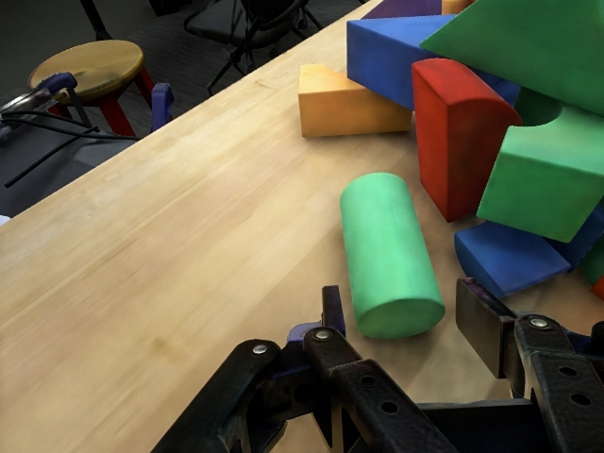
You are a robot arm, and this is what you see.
- Could you tell me whether the green cylinder block at (382,215) would fit into a gap 1.5cm wide? Answer in JSON.
- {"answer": false}
- Estimate how far the orange block at (334,114) lies from the green cylinder block at (382,215) in the physical scene. Answer in centimetres. Answer in JSON.
- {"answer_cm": 11.3}
- Okay, and how long is the green cylinder block at (382,215)? Answer in centimetres. Answer in JSON.
- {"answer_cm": 7.9}
- Need the closer of the orange block at (334,114) and the green cylinder block at (382,215) to the camera. Answer in JSON.
- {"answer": "green cylinder block"}
